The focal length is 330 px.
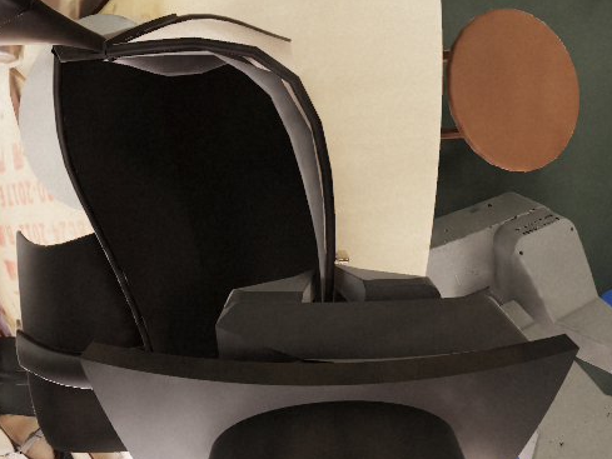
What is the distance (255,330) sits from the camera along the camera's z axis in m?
0.07

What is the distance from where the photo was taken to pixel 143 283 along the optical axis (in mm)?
135

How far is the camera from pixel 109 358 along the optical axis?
53 millimetres

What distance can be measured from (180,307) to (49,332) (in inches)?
3.40

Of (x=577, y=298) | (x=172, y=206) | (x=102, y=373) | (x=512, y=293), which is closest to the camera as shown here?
(x=102, y=373)

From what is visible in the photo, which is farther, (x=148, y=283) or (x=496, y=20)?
(x=496, y=20)

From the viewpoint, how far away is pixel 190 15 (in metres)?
0.09

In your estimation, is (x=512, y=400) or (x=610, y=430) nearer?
(x=512, y=400)

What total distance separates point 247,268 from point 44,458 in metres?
0.56

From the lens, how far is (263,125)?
0.703 feet

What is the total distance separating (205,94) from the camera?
206 millimetres

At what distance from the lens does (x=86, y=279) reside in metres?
0.11

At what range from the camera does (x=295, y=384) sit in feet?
0.17

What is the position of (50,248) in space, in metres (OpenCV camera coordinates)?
(-0.102, 0.009, 0.104)

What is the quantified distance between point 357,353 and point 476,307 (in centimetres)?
3.2

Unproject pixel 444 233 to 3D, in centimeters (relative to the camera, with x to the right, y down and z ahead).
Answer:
(39.2, 1.3, 87.5)

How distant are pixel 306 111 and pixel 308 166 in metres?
0.03
